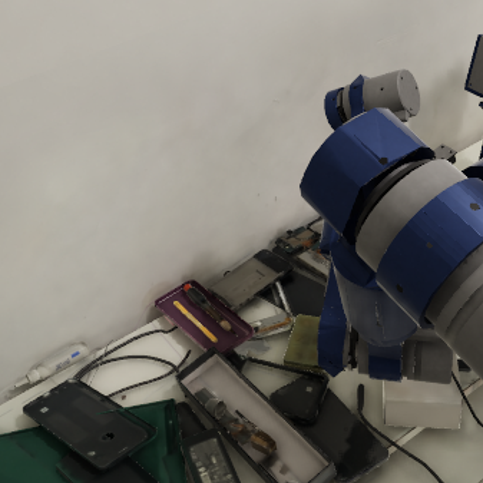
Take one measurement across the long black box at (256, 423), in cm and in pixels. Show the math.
Actual span ≈ 7.1 cm
Edges: (232, 447), (276, 406)
Apparent span = √((276 − 232)² + (447 − 406)²) = 60 px
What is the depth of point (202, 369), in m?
1.03
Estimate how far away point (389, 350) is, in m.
0.68
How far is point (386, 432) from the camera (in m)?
0.95
